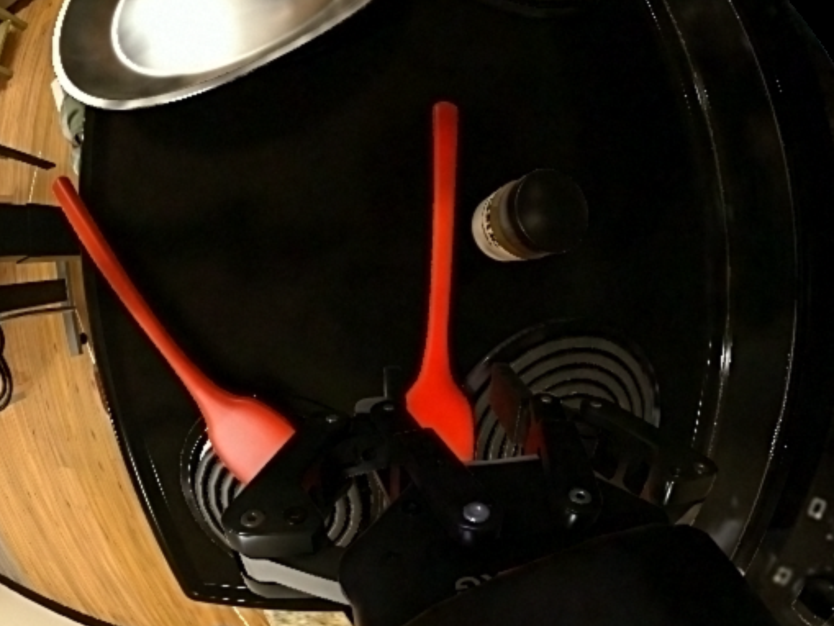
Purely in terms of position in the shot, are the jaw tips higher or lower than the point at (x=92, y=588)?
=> In the shot, the jaw tips appear higher than the point at (x=92, y=588).
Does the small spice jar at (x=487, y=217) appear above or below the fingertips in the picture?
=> In the picture, the small spice jar at (x=487, y=217) is above the fingertips.
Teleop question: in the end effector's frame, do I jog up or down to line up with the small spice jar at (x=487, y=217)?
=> Go up.
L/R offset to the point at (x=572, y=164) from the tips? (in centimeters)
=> Close to 11.3cm right.
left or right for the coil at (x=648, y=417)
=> It's right for the coil at (x=648, y=417).
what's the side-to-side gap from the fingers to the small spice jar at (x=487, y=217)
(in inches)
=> My estimate is 1.1in right.
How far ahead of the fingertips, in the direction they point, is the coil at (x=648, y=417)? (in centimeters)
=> Around 5.8cm to go.
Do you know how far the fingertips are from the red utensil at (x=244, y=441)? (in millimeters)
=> It measures 151mm.
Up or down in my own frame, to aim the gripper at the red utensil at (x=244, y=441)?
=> Move down.
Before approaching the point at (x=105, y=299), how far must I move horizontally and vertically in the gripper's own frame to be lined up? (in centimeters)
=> You'd move 25.0cm left and 2.9cm up.
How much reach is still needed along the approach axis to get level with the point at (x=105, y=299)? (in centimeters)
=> Roughly 8.4cm.
